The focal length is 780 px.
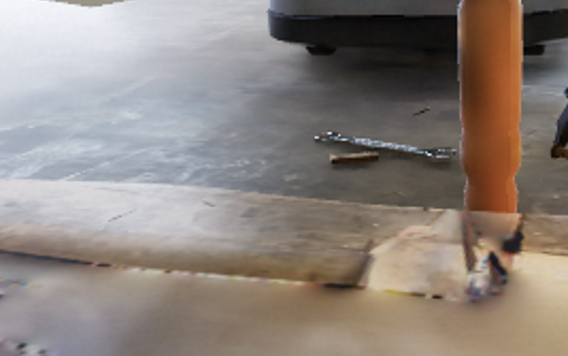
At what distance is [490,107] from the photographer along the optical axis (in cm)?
68.0

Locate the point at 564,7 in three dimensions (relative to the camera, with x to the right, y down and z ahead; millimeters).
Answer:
(445, -271, 1217)

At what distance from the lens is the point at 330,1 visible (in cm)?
131.0

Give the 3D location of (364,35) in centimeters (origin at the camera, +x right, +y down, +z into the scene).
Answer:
(13.7, -23.7, 130.4)

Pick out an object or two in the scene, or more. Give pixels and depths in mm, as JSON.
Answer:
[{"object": "silver open end wrench", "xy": [449, 154], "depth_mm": 924}]

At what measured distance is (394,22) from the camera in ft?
4.194

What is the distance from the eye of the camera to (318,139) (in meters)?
1.010

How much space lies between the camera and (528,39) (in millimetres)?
1218

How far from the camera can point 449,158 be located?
0.903 metres

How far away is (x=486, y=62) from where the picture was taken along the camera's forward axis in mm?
667

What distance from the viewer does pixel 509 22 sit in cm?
65.7

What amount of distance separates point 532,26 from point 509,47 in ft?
1.953
